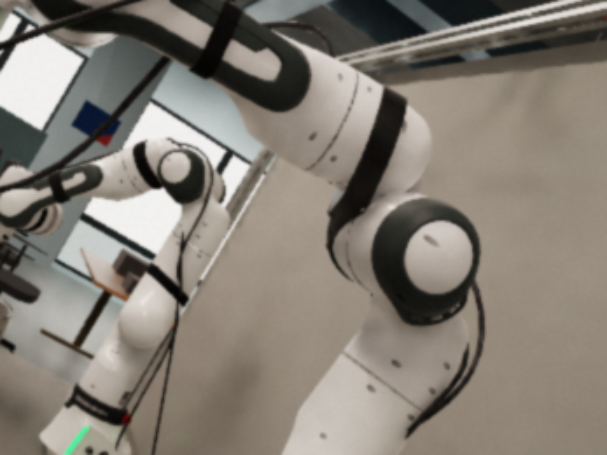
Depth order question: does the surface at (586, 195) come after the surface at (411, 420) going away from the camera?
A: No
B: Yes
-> B
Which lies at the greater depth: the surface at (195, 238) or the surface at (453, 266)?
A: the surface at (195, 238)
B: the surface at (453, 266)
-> A
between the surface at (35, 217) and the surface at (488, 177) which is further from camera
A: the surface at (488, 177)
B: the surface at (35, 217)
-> B
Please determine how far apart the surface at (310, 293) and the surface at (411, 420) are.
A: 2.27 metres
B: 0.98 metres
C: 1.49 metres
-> B
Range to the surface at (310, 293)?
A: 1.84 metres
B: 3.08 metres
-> A
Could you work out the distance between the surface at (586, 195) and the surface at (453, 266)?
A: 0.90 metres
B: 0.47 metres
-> B
